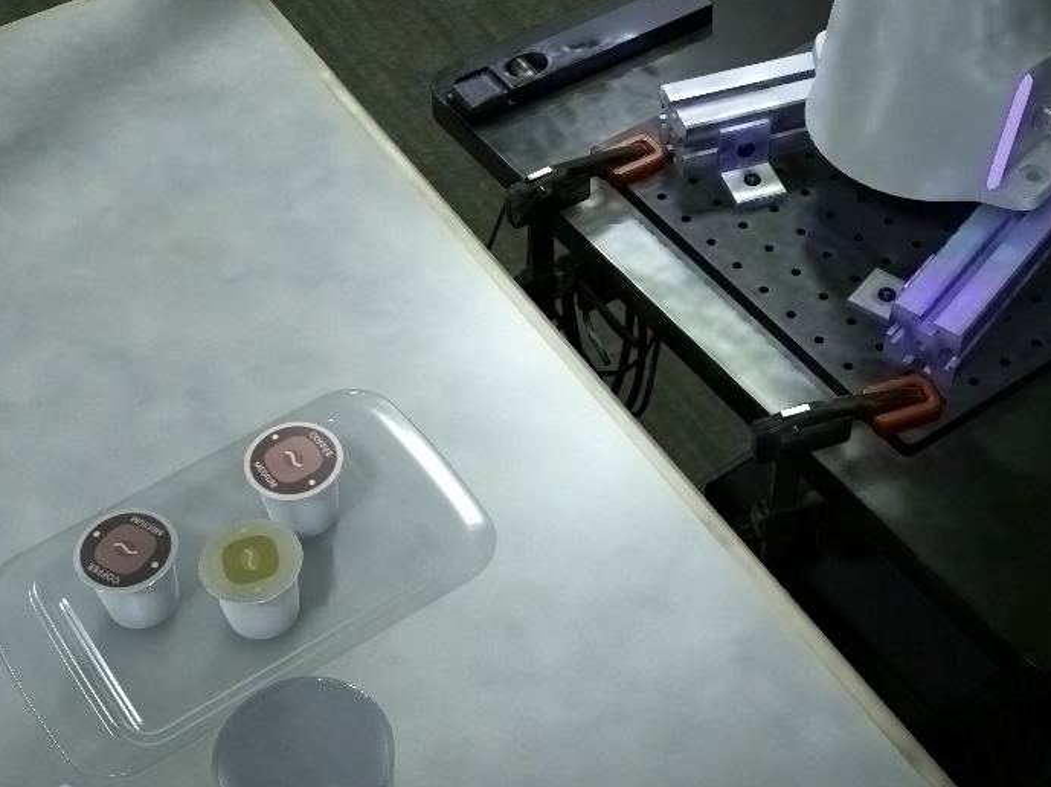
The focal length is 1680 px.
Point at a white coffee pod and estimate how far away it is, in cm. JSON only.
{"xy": [115, 548], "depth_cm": 82.5}
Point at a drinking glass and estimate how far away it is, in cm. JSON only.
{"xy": [296, 775], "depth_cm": 76.6}
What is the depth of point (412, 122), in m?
2.250
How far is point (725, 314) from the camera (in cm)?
102.1
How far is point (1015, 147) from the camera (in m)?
0.972
